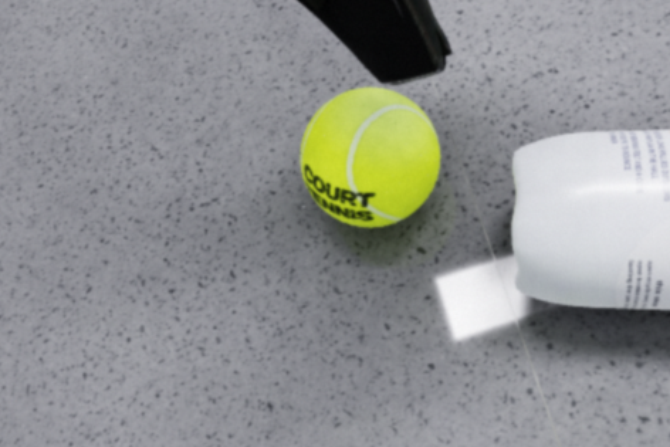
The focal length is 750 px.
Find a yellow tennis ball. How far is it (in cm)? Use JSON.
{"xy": [391, 173], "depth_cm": 33.2}
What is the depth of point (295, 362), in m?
0.37
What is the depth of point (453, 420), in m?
0.34
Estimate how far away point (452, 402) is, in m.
0.34
